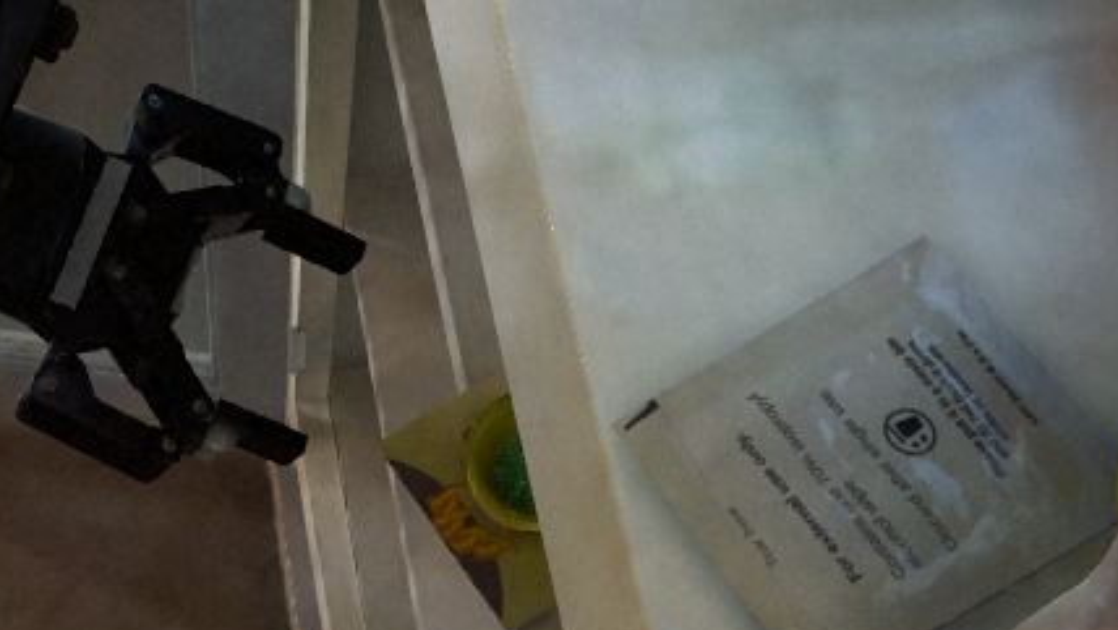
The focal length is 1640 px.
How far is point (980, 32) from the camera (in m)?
0.35
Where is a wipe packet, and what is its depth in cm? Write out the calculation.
Location: (863, 529)
Endpoints: (791, 314), (970, 611)
Span in the image = √((970 - 791)² + (611 - 314)²) = 347 px
Real span ≈ 6.5 cm
Depth = focal length × real span / span in the image = 1640 × 6.5 / 347 = 30.7 cm
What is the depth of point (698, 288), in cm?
32.1
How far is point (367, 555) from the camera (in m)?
1.31
